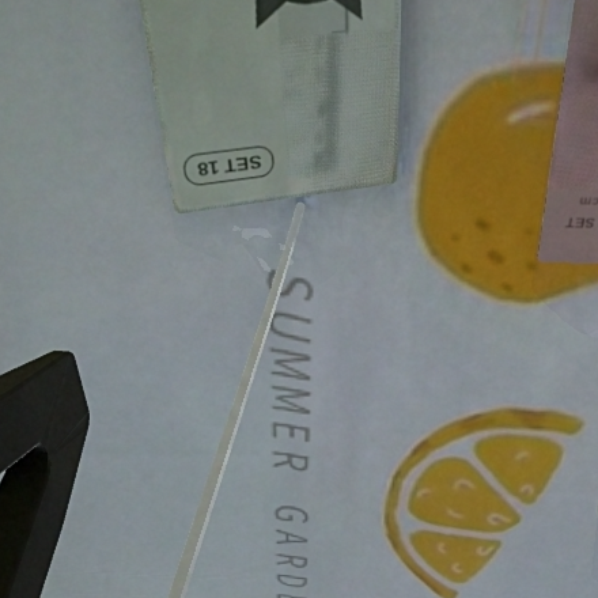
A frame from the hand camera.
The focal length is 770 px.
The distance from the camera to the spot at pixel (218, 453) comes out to 20.4 cm.
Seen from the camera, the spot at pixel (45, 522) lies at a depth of 11.1 cm.
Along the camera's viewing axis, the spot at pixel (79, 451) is 12.2 cm out.
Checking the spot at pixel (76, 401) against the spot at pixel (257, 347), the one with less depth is the spot at pixel (76, 401).
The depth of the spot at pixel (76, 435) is 12.1 cm.
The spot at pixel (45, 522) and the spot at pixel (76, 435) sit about 1.5 cm from each other.
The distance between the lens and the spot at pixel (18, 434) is 10.2 cm.
